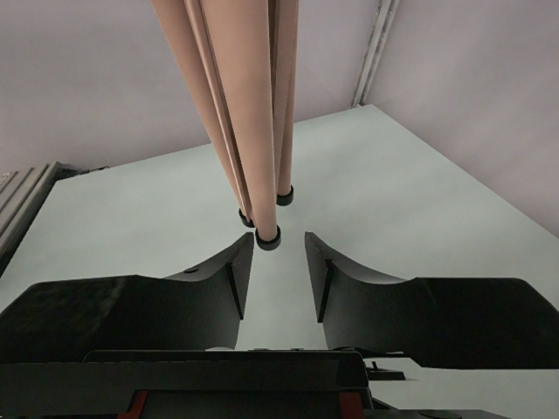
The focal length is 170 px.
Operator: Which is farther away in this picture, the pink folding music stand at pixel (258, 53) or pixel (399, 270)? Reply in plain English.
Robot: Farther: pixel (399, 270)
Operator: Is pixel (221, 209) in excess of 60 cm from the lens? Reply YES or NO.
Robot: NO
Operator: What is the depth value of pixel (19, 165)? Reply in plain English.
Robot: I'd estimate 34.8 cm.
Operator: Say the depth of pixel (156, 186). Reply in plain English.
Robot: It's 30.4 cm away.
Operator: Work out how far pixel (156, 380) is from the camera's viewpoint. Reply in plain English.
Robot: 2.2 cm from the camera.
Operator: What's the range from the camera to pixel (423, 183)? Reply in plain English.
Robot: Roughly 27.0 cm from the viewpoint.
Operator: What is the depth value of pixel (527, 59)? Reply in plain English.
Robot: Somewhere near 20.5 cm.
